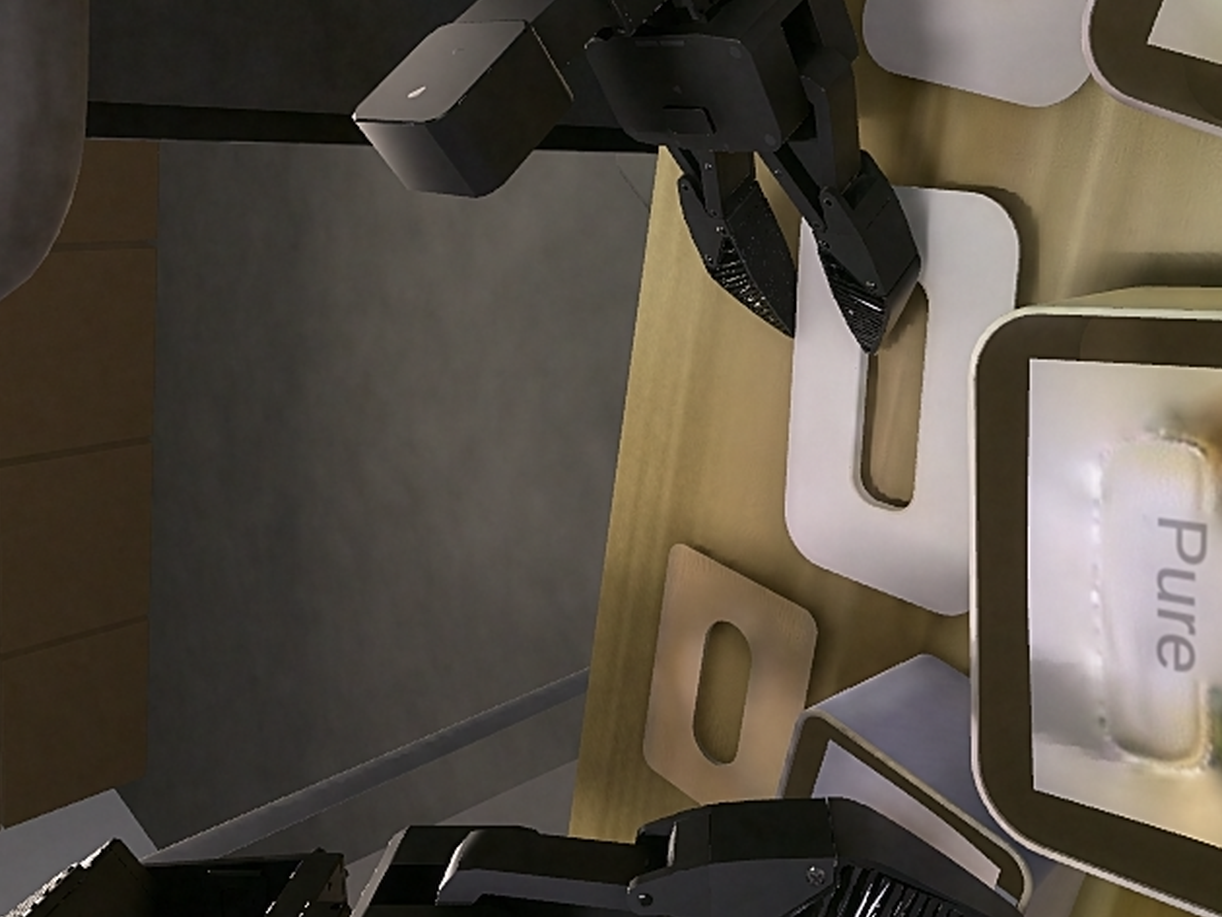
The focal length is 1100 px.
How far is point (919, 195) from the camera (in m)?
0.443
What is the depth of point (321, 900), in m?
0.310
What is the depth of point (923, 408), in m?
0.453
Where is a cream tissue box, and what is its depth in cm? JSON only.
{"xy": [1151, 702], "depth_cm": 33.7}
